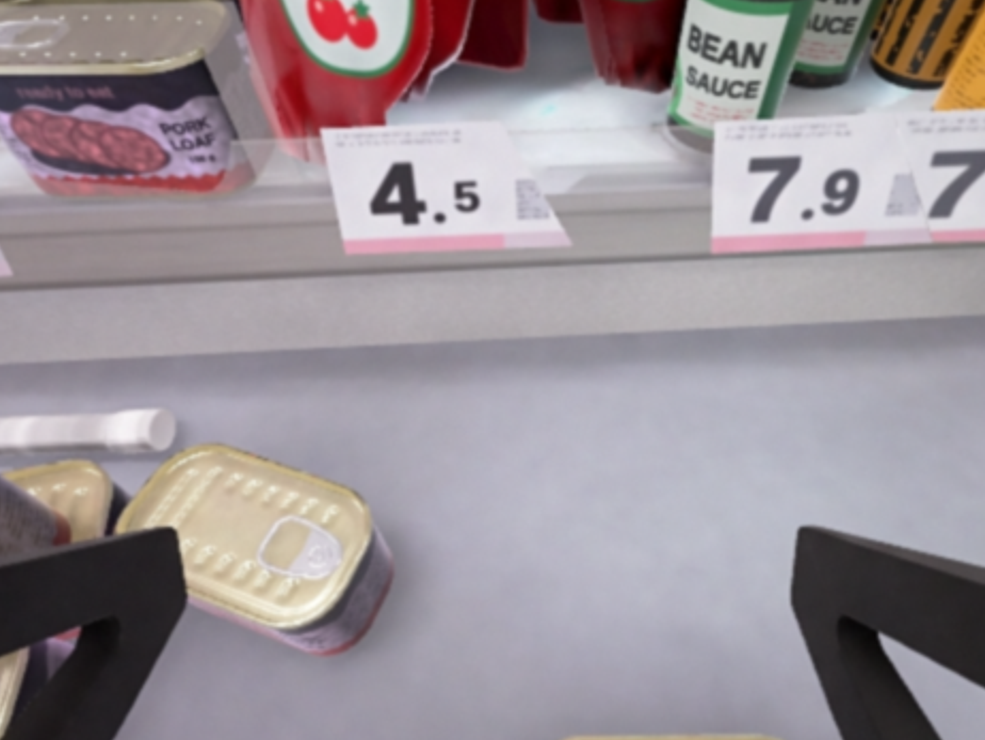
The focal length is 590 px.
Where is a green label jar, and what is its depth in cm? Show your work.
Position in the image: (768, 3)
Endpoints: (684, 17), (801, 38)
Size in pixels = √((801 - 684)² + (38 - 17)²) = 119 px
Real size ≈ 4.6 cm
Depth = focal length · real size / size in pixels = 590 · 4.6 / 119 = 22.8 cm
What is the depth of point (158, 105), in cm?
21.6
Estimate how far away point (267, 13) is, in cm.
22.7
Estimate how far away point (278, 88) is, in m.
0.243
